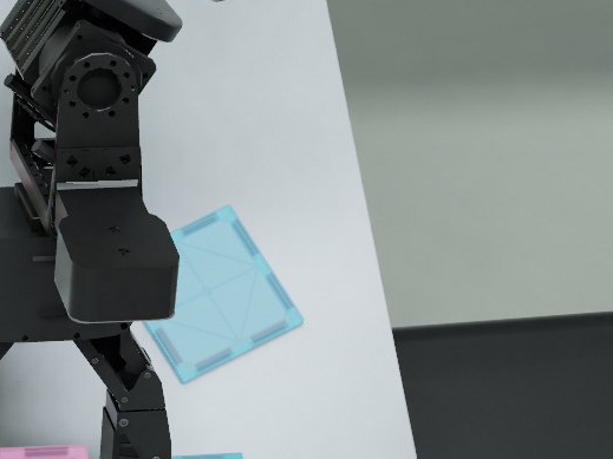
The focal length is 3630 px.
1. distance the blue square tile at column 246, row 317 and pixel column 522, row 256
0.95m
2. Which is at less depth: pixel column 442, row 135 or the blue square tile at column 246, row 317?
the blue square tile at column 246, row 317
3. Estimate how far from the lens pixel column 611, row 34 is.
2.89m
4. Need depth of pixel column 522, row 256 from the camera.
2.79m
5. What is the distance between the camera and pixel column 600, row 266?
2.80m
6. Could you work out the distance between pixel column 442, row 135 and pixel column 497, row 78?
0.07m
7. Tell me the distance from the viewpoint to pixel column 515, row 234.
2.80m
